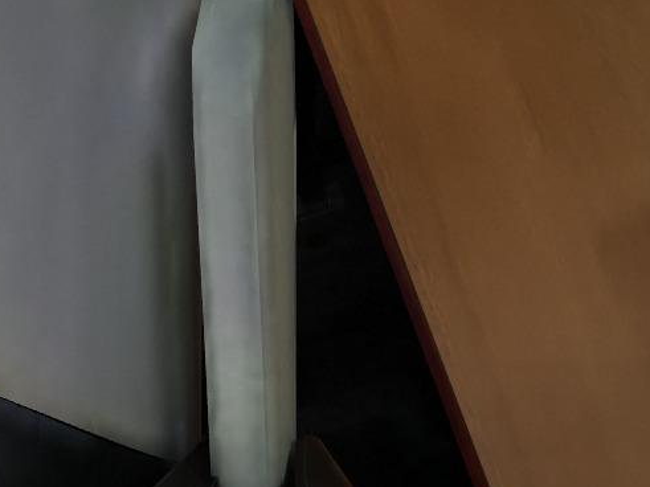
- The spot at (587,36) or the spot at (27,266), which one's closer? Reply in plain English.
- The nearer one is the spot at (27,266).
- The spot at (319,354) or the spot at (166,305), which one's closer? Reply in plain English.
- The nearer one is the spot at (166,305).
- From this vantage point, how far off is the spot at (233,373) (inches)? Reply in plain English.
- 3.9in.
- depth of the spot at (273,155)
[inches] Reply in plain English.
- 3.9in, roughly.
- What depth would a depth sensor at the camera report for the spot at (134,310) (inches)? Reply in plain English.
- Roughly 4.2in.
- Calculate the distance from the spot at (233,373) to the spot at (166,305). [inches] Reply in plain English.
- It's about 0.7in.
